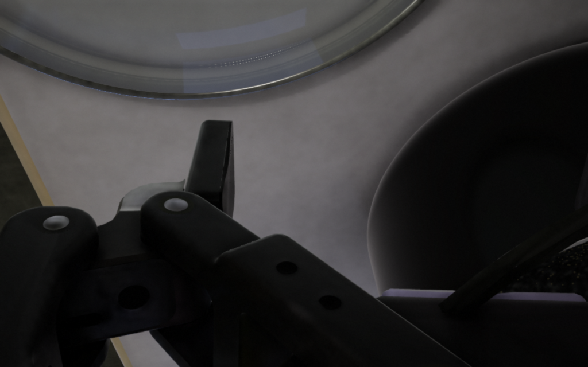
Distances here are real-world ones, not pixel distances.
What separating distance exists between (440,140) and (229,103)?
0.100 m

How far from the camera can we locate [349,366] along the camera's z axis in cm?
7.9

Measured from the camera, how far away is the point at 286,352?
106 millimetres

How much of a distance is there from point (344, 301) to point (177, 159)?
27.4 cm

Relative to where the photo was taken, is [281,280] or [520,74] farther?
[520,74]

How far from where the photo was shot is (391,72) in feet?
1.068

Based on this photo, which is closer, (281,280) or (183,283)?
(281,280)

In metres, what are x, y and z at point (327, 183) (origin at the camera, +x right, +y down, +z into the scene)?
(0.018, 0.000, 0.379)

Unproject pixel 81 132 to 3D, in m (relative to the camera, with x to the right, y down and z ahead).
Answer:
(-0.102, -0.025, 0.332)

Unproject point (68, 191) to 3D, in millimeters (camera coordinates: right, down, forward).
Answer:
(-117, 4, 361)

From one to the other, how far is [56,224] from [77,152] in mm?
244

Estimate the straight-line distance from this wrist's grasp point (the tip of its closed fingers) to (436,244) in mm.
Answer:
134

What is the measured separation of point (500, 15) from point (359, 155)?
0.331 ft

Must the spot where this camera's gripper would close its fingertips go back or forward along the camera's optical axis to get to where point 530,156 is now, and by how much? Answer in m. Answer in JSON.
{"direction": "forward", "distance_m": 0.106}

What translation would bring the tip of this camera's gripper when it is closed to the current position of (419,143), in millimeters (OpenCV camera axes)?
(32, -9, 154)

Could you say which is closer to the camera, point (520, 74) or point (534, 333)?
point (534, 333)

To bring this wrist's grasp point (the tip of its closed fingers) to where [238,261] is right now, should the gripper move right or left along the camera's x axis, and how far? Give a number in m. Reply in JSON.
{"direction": "left", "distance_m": 0.035}

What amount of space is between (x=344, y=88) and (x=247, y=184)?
0.080 meters

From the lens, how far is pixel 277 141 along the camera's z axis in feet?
1.151

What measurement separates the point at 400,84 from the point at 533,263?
0.808ft

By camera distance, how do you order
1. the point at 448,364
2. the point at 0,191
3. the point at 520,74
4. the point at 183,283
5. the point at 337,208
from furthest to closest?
1. the point at 0,191
2. the point at 337,208
3. the point at 520,74
4. the point at 183,283
5. the point at 448,364

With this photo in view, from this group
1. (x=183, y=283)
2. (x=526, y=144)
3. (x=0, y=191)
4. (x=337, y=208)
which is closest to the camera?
(x=183, y=283)

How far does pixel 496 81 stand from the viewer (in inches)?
12.23

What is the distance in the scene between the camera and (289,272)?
0.093m

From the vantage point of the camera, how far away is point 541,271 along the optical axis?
0.464 meters

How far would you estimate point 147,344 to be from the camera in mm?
484

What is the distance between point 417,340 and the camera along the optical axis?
0.268 ft
